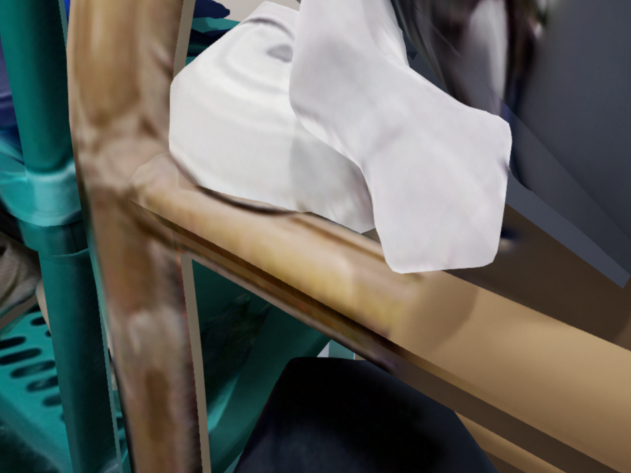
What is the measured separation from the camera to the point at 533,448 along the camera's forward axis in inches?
5.17

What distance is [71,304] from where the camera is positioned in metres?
0.241

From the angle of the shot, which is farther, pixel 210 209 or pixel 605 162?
pixel 210 209

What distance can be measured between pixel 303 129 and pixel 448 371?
65 mm

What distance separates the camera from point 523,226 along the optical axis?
193 millimetres

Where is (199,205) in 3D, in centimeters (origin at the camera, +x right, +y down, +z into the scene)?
(-3.1, -0.8, 15.8)

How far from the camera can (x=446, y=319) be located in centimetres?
12.1

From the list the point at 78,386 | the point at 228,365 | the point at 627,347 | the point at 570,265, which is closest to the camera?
the point at 627,347

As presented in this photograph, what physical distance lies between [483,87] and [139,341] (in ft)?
0.452

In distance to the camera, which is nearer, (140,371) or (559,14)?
(559,14)

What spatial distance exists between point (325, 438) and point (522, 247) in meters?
0.153

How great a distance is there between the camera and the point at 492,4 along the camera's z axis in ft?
0.374

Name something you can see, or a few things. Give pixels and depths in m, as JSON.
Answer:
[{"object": "pale sock", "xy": [402, 145], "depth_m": 0.092}]

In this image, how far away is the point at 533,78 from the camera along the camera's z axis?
11.9cm

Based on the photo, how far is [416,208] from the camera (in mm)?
89

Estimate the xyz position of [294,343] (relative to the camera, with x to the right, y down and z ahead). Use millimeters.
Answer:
(-15, 76, 421)

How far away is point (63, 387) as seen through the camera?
25.9 centimetres
